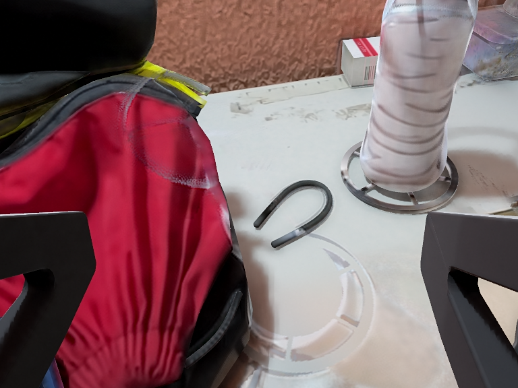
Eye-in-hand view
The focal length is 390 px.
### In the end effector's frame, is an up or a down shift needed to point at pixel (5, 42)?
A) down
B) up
B) up

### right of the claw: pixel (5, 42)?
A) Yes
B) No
B) No

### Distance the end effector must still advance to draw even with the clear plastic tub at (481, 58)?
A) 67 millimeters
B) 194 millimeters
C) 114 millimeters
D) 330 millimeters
D) 330 millimeters

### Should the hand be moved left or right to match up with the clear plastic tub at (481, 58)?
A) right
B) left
A) right

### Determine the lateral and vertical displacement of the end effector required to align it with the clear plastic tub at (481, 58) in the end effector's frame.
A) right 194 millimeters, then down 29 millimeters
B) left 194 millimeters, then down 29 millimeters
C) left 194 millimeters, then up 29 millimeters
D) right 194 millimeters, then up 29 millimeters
D) right 194 millimeters, then up 29 millimeters

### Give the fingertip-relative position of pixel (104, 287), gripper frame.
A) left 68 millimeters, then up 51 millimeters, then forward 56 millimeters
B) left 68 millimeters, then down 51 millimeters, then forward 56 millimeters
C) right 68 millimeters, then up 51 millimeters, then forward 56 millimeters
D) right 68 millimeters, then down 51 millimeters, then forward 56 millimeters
B) left 68 millimeters, then down 51 millimeters, then forward 56 millimeters

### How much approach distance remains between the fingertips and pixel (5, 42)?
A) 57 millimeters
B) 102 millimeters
B) 102 millimeters

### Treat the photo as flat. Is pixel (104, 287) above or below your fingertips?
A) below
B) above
A) below

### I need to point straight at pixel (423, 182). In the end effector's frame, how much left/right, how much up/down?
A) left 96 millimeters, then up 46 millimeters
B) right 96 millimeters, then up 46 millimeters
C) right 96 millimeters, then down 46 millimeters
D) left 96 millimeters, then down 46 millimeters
C) right 96 millimeters, then down 46 millimeters

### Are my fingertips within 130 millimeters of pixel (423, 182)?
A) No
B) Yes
A) No

